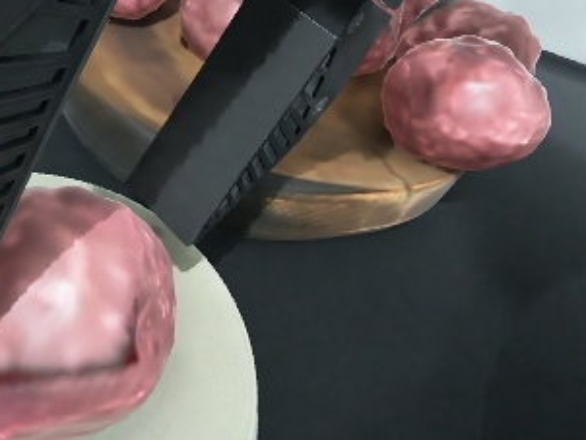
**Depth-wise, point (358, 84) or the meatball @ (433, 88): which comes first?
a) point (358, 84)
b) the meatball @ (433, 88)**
b

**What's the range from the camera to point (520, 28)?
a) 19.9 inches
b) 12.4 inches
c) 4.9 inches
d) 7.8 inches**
b

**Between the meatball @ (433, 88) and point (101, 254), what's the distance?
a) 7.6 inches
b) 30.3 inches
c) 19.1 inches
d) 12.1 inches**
a

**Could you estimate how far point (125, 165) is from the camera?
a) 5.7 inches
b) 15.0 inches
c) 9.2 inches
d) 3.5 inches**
c

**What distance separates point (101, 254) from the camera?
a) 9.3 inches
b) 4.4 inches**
b

